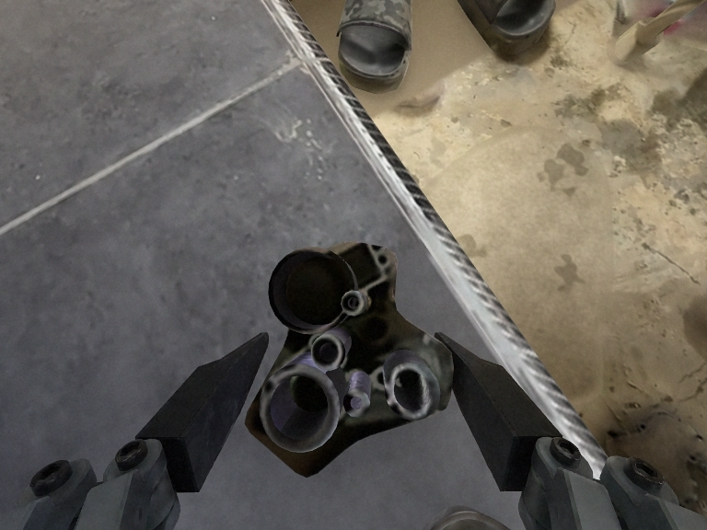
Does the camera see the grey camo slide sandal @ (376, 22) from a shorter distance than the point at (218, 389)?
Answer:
no
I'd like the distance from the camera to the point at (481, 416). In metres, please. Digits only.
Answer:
0.076
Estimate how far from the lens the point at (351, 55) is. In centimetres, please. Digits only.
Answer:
36.7
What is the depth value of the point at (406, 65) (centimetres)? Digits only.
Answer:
36.4
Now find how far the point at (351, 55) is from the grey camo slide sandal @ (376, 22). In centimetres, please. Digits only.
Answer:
5.1
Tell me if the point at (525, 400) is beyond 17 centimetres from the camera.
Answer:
no
